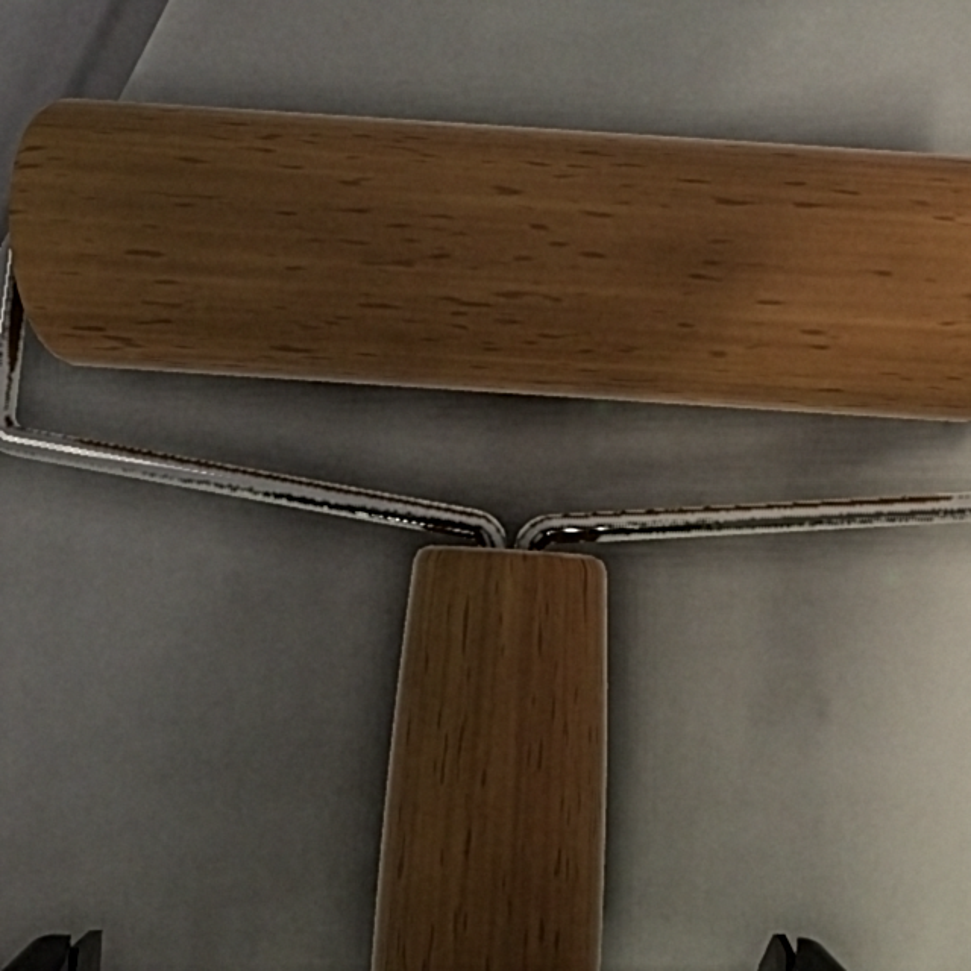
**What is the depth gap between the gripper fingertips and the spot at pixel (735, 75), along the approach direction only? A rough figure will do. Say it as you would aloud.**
seven centimetres

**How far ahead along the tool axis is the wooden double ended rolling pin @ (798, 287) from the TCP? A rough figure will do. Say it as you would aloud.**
three centimetres

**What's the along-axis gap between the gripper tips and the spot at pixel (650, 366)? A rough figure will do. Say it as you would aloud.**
three centimetres

